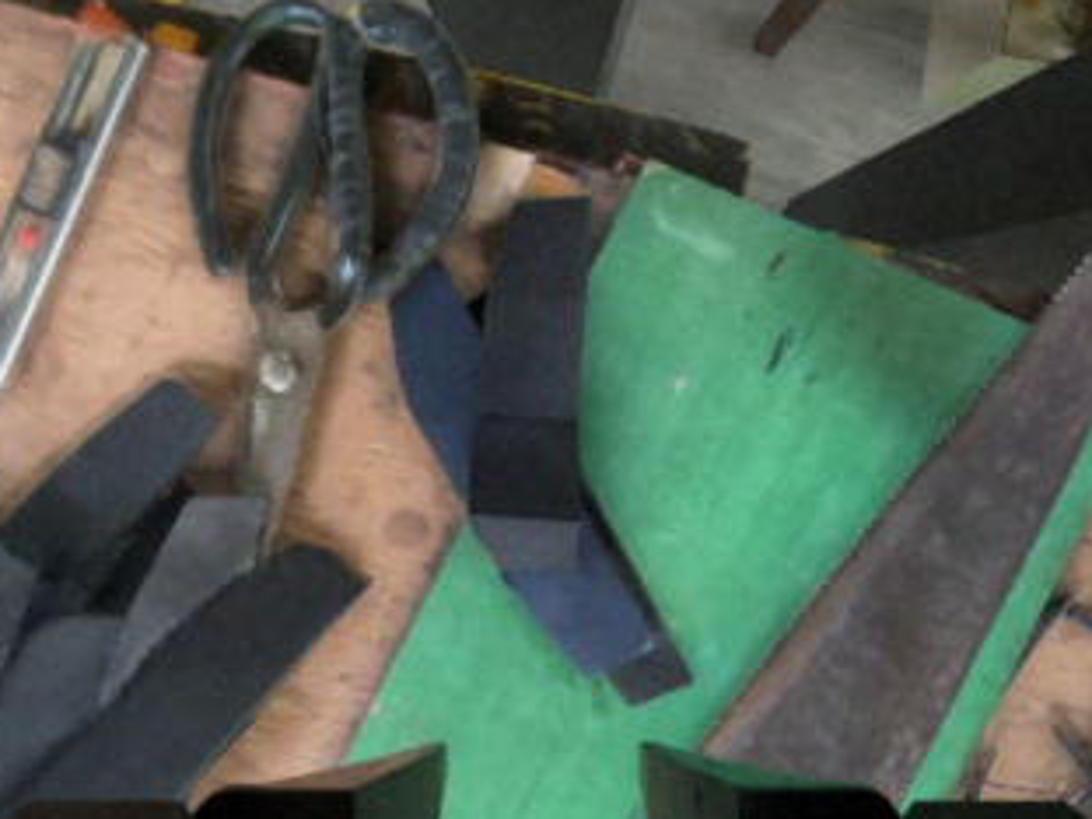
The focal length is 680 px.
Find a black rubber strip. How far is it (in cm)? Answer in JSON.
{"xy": [523, 316], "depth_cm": 26.3}
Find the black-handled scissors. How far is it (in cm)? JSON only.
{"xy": [281, 344], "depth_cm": 26.6}
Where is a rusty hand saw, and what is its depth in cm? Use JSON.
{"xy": [929, 600], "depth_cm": 26.8}
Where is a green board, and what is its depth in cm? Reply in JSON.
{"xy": [757, 460], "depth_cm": 26.9}
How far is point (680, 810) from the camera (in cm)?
14.8
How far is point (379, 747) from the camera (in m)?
0.270
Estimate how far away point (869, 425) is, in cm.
26.9
